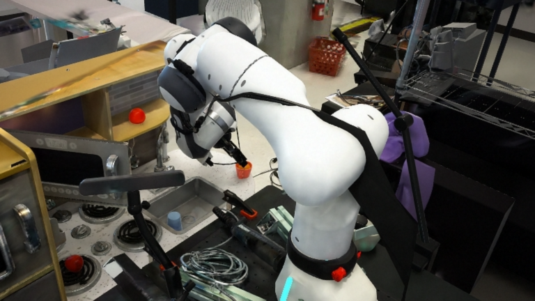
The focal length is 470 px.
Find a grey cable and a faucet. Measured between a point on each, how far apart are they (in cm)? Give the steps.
Grey cable: at (233, 258), depth ≈ 103.8 cm
Faucet: at (159, 151), depth ≈ 146.3 cm
Offset in the image plane ≈ 35.1 cm
Depth offset = 146.3 − 103.8 = 42.5 cm
Total distance = √(offset in the image plane² + depth offset²) = √(35.1² + 42.5²) = 55.1 cm
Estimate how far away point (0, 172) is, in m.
0.817
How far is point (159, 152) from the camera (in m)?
1.465
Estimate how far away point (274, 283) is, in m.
1.032
